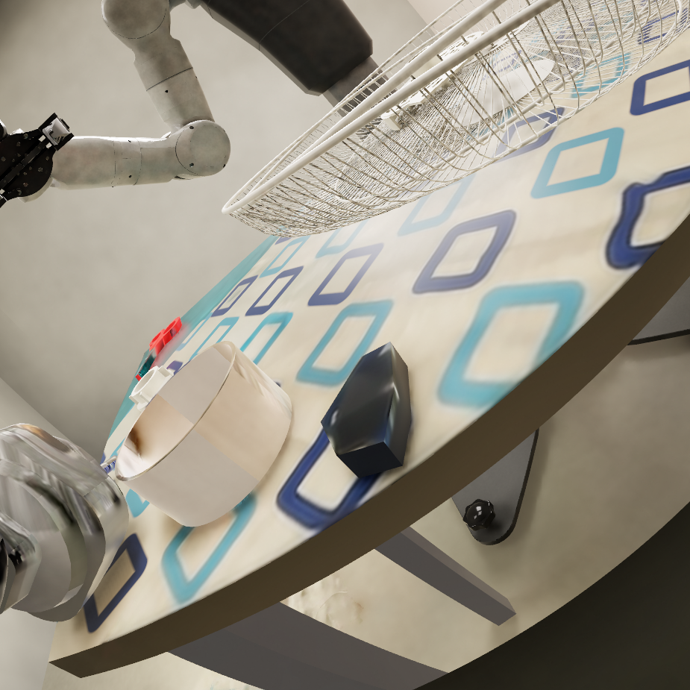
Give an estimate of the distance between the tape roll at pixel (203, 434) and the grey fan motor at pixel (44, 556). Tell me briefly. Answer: Approximately 9.4 centimeters.
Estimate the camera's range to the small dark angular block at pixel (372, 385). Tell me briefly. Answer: The camera is 15.1 centimeters from the small dark angular block at pixel (372, 385).
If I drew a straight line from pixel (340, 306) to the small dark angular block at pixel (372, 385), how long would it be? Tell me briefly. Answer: Looks like 10.3 centimeters.
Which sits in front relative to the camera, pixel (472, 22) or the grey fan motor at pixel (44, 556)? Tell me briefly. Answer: Pixel (472, 22), by the look of it.
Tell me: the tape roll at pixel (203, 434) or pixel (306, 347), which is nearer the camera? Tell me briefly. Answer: The tape roll at pixel (203, 434) is closer to the camera.
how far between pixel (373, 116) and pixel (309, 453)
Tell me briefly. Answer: 12.3 centimeters or so.
